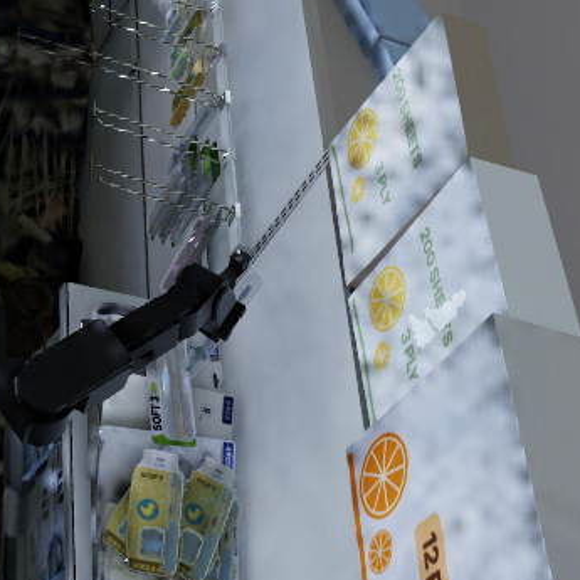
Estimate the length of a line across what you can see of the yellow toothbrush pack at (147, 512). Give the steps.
Real size ≈ 8.1 cm
Opposite edges: (127, 512), (181, 514)
Size in the image = sqrt((181 - 127)^2 + (514 - 512)^2) = 54 px
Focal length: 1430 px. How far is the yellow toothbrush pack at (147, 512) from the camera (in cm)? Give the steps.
Distance from the camera = focal length * real size / size in the image = 1430 * 8.1 / 54 = 214.5 cm
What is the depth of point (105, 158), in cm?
347.5
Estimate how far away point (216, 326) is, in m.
2.176
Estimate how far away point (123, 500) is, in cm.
219.4
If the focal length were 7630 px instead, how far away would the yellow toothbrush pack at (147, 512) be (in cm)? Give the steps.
Distance from the camera = focal length * real size / size in the image = 7630 * 8.1 / 54 = 1144.5 cm
